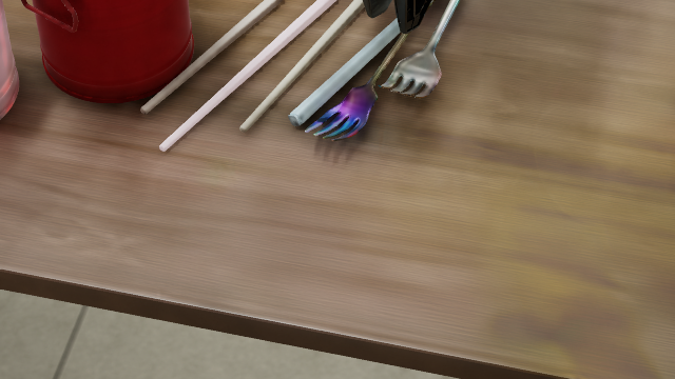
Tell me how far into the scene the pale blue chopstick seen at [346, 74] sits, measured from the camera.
97.5 centimeters
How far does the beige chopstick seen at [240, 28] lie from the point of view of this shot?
100.8 centimeters
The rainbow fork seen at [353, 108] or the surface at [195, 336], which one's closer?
The rainbow fork seen at [353, 108]
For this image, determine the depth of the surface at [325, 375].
176.2 centimeters
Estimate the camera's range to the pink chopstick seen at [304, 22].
101.0 centimeters
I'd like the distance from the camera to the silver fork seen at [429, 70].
98.4 centimeters
